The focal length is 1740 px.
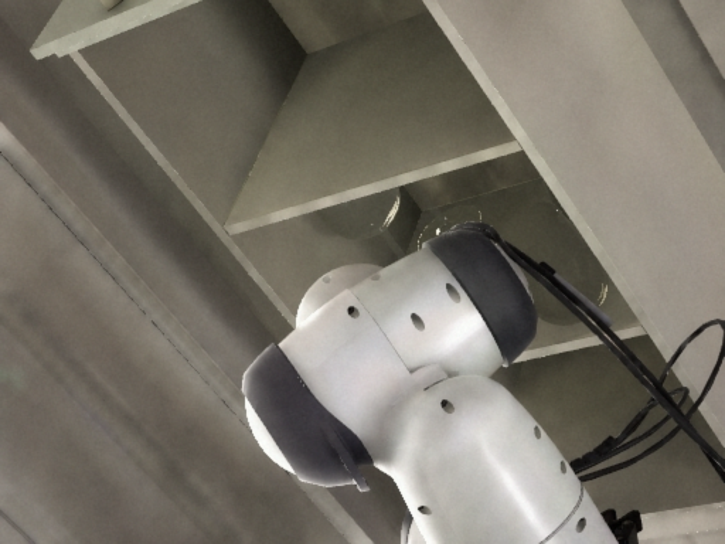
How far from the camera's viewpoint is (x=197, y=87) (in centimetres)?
175.6

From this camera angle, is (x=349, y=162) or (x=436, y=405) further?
(x=349, y=162)

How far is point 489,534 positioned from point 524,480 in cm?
4.1

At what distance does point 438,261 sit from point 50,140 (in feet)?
2.390

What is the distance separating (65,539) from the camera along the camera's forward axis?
5.586ft

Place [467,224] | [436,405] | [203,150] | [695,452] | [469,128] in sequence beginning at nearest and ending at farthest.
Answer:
[436,405] < [467,224] < [469,128] < [203,150] < [695,452]

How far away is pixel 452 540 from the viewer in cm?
112.9

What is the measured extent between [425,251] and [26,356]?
2.115 feet

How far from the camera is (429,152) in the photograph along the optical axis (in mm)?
1616

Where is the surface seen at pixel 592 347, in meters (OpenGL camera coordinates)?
(0.279, -0.092, -2.108)

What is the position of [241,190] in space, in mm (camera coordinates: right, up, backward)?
(-124, 83, -1776)

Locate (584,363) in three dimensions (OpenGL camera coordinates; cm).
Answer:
(26.7, -11.0, -209.5)

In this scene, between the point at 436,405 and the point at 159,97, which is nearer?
the point at 436,405

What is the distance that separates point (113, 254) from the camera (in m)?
1.852

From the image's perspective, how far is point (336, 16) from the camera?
6.159 feet

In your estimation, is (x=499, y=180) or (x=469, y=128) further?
(x=499, y=180)

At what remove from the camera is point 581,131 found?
162.5 cm

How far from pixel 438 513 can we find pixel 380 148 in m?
0.616

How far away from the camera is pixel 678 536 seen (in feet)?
6.218

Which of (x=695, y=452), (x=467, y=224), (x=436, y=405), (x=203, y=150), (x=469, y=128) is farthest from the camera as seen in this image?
(x=695, y=452)

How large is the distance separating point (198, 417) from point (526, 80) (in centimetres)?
59.3

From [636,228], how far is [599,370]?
425 mm

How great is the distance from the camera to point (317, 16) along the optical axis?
188.6cm
